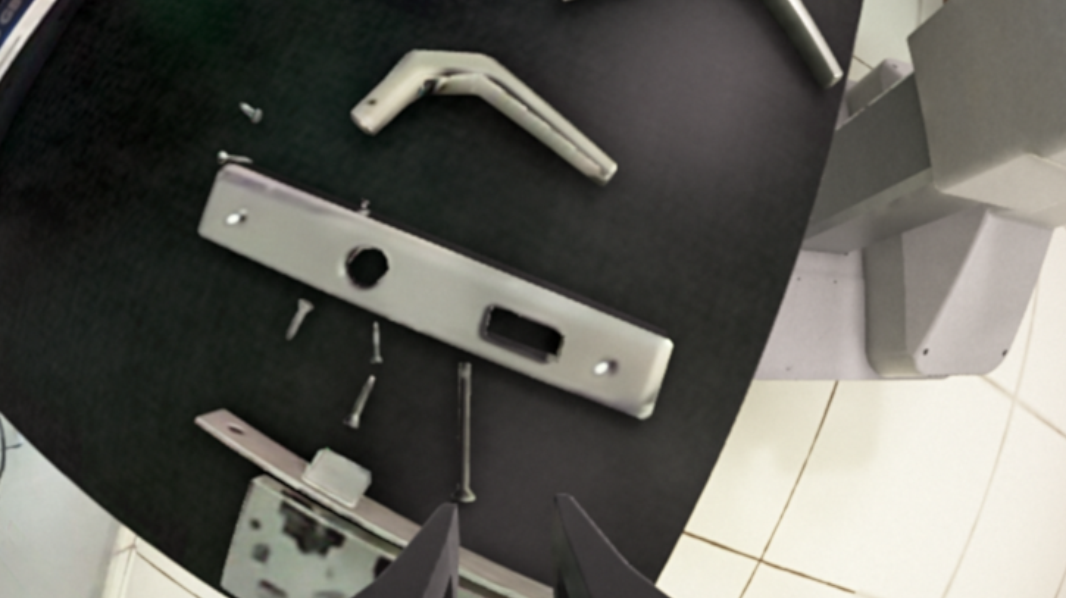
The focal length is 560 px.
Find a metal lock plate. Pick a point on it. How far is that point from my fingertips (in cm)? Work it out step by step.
Where the fingertips would meet: pixel (505, 521), depth ≈ 10.8 cm
Metal lock plate: pixel (603, 341), depth ≈ 19.1 cm
Forward = object depth - fingertip depth = 19.1 - 10.8 = 8.3 cm
Right of the fingertips ≈ 3.1 cm
Down from the fingertips ≈ -3.0 cm
Distance = √(forward² + right² + down²) = √(8.3² + 3.1² + (-3.0)²) = 9.4 cm
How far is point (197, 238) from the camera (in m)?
0.198
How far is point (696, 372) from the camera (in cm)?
19.9
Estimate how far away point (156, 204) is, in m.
0.200
